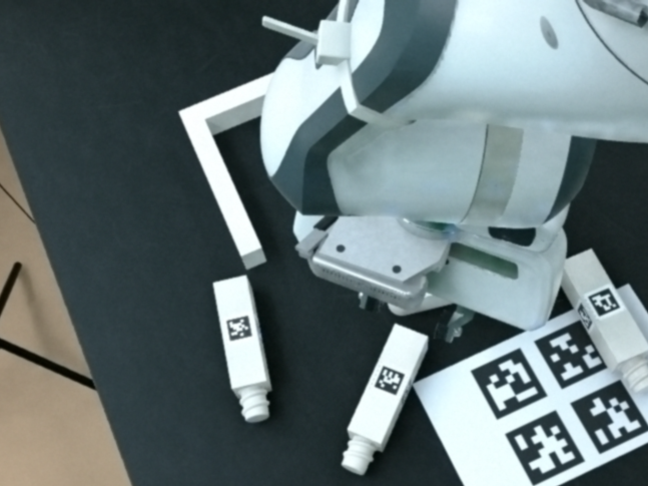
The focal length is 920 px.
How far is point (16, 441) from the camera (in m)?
1.576
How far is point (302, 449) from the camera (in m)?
0.776
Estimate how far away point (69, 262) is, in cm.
86.6
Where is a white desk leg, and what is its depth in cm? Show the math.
Position in the image: (358, 456)
Opposite edges: (351, 471), (412, 330)
Size in the image = √((412 - 351)² + (471 - 330)²) = 154 px
Physical size ≈ 12.8 cm
Distance from the camera = focal length × physical size / size in the image = 920 × 12.8 / 154 = 76.5 cm
